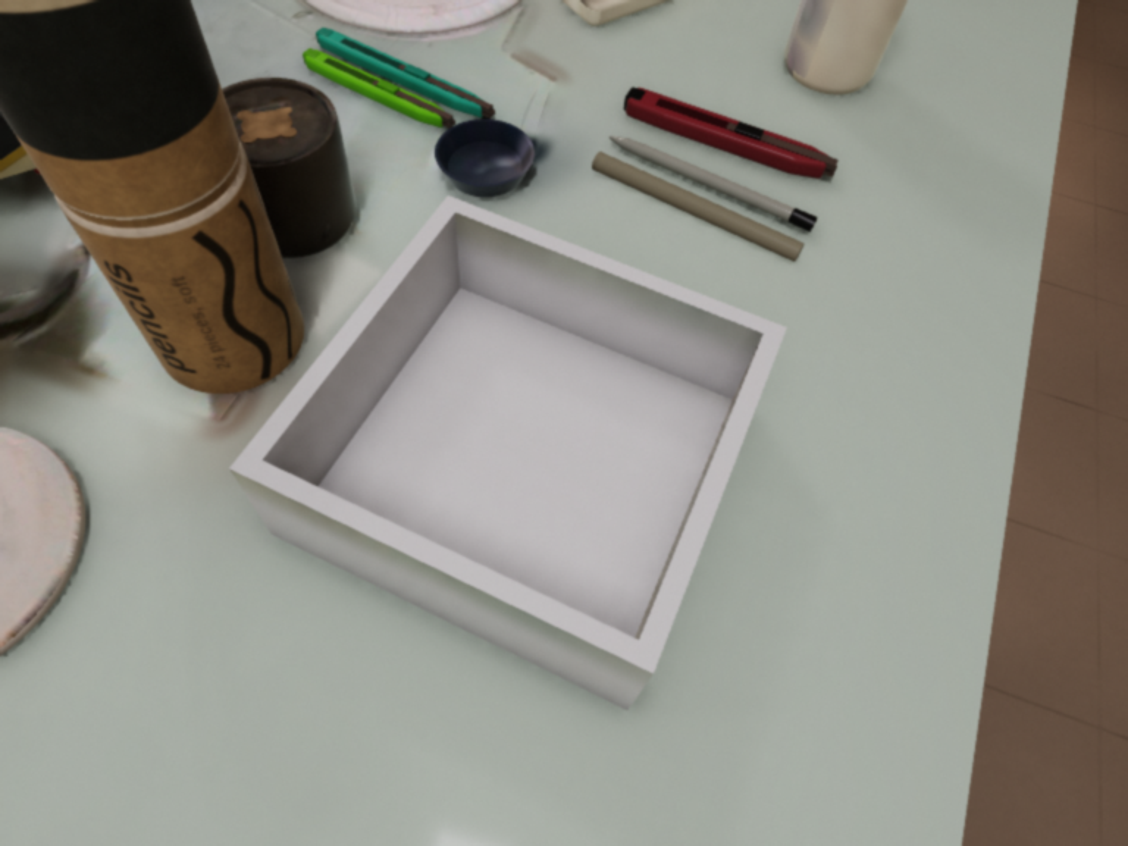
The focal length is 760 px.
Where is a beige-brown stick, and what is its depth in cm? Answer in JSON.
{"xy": [729, 225], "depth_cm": 42.8}
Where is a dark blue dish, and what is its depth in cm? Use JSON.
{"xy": [475, 146], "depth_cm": 45.4}
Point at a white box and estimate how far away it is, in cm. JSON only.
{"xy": [558, 391], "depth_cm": 36.0}
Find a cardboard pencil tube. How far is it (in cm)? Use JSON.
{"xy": [222, 309], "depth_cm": 31.1}
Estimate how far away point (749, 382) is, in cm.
30.7
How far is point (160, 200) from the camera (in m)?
0.26
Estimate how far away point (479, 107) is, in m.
0.47
